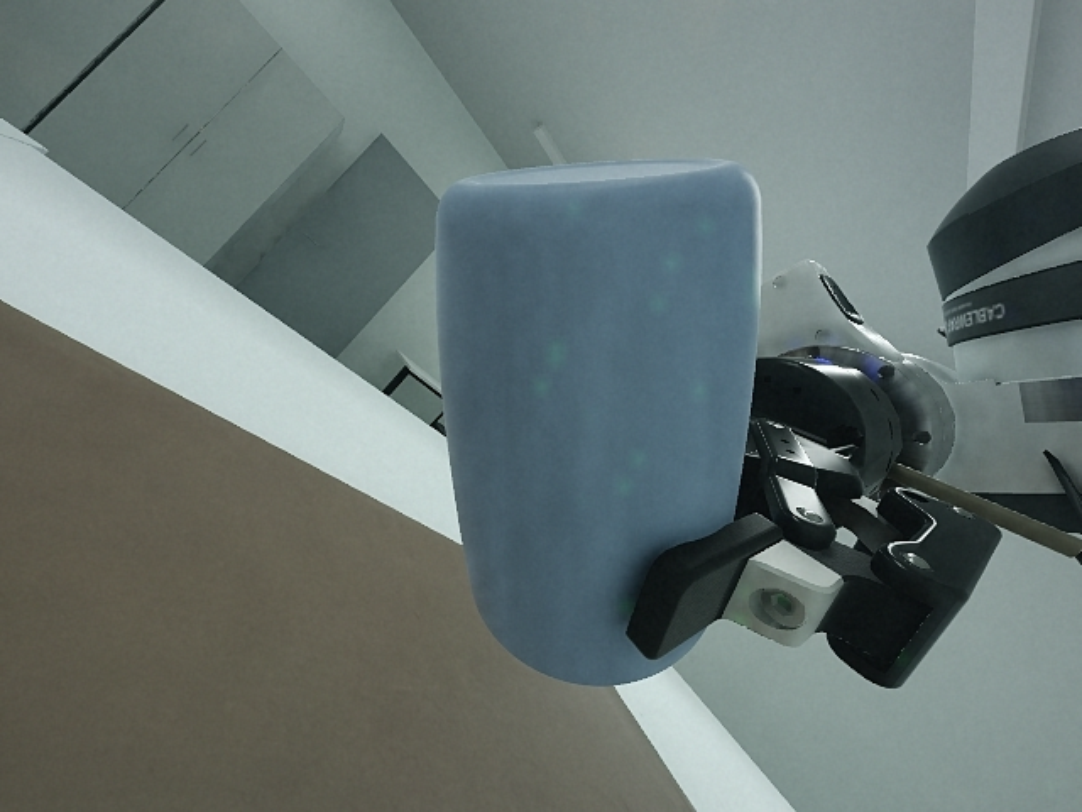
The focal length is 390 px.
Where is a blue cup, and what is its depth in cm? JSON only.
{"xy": [540, 374], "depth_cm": 5.7}
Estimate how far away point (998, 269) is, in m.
0.184
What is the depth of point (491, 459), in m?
0.069
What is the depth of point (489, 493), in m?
0.074
